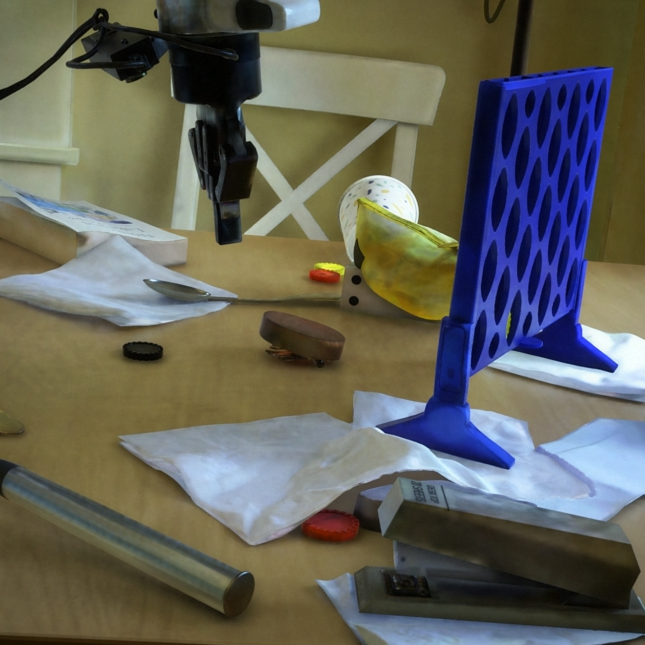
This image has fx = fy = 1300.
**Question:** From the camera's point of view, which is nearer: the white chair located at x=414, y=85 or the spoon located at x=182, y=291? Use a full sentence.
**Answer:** Between the white chair located at x=414, y=85 and the spoon located at x=182, y=291, the one closer to the camera is the spoon.

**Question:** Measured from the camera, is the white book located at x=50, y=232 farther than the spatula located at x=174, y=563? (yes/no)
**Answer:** Yes

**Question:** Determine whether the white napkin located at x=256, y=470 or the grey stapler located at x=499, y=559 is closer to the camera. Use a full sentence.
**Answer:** Of the white napkin located at x=256, y=470 and the grey stapler located at x=499, y=559, nearest the camera position is the grey stapler.

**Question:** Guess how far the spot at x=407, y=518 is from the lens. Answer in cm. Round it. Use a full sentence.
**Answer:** The estimated depth of the spot at x=407, y=518 from the camera is 63 centimeters.

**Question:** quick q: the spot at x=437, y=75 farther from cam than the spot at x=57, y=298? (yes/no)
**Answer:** Yes

